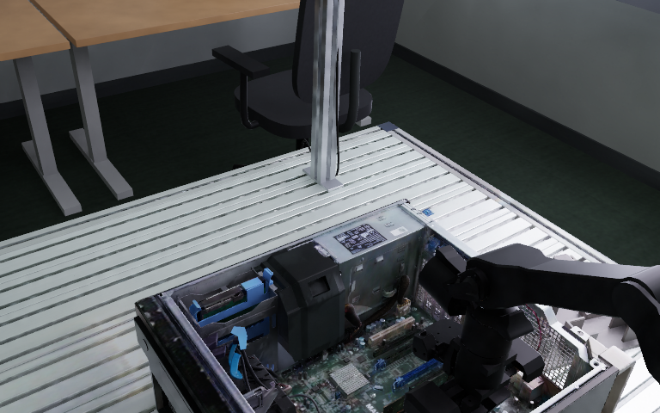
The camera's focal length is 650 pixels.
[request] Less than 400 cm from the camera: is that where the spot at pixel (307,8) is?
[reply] Yes.
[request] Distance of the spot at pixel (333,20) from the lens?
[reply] 121 cm.
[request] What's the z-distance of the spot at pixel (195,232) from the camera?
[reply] 124 cm.
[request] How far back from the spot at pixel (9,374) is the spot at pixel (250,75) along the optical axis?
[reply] 129 cm.
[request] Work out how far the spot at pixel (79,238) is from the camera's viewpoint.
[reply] 121 cm.
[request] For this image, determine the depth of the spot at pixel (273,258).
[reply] 91 cm.
